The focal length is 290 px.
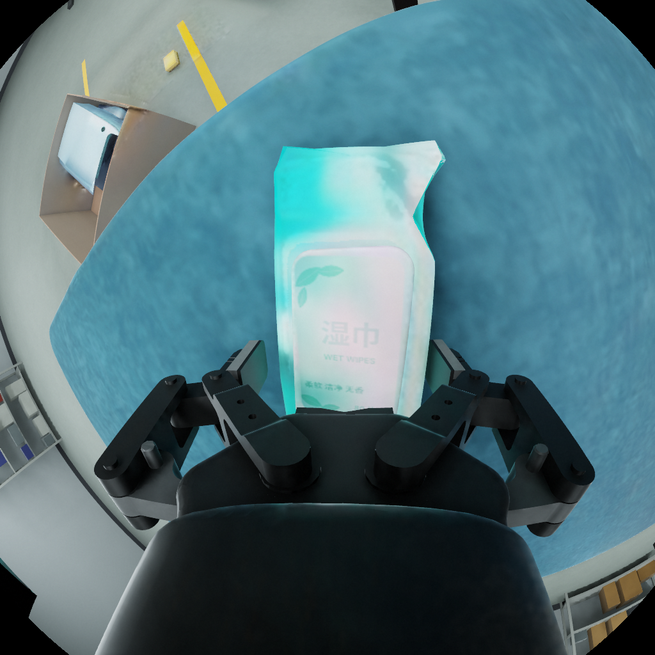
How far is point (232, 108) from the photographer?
15.4 cm

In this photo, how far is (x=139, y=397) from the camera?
280mm

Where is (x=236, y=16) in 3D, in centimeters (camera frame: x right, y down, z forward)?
(-37.4, -127.4, 63.3)

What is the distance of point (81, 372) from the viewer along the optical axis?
0.317m

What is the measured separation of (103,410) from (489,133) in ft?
1.747

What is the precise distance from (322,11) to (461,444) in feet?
4.210

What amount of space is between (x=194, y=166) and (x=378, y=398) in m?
0.203

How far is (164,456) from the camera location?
0.072m

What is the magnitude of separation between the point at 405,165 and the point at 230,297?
0.147 m

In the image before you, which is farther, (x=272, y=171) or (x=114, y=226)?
(x=114, y=226)

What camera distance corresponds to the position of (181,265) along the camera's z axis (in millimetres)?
204

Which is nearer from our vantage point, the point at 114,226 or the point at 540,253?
the point at 540,253

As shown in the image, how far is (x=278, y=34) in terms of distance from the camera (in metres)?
0.649

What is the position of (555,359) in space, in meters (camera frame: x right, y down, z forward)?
(0.157, 0.022, 0.154)

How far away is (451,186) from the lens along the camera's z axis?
0.463 ft

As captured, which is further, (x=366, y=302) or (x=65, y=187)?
(x=65, y=187)

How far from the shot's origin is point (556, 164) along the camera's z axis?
0.116 metres
